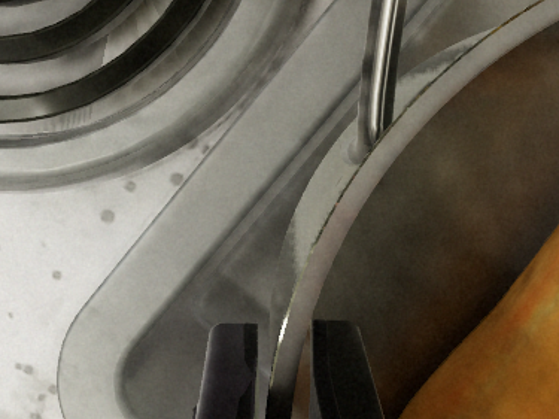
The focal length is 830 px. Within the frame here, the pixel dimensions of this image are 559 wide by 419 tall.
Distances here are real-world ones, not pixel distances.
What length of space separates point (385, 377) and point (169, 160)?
6.6 cm

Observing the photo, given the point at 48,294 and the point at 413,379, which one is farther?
the point at 48,294

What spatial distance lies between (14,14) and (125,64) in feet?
0.098

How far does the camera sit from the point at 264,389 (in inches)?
9.93

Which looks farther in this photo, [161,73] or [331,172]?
[161,73]

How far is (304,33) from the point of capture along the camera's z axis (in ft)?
0.591

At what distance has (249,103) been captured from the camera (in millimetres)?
181

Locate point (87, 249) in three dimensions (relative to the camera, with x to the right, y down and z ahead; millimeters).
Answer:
(-43, 9, 187)

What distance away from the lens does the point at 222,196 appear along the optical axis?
18.3cm

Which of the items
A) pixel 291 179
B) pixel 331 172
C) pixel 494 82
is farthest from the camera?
pixel 291 179

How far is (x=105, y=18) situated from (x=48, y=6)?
0.063ft

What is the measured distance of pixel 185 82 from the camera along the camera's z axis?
0.170 metres

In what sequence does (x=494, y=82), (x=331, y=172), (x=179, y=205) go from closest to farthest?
(x=331, y=172), (x=494, y=82), (x=179, y=205)

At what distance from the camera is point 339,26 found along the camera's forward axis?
0.582ft

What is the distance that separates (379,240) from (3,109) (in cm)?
7.8

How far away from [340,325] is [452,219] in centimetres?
5.6

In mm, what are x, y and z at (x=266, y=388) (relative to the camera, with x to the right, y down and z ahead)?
(-4, 55, 254)

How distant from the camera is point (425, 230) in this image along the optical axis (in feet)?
0.533

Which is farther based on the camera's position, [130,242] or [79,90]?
[130,242]

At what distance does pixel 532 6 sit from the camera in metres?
0.097

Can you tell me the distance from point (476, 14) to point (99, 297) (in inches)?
5.41

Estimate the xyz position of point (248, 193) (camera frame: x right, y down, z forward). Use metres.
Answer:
(-0.007, -0.004, 0.183)

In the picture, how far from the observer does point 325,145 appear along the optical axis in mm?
250
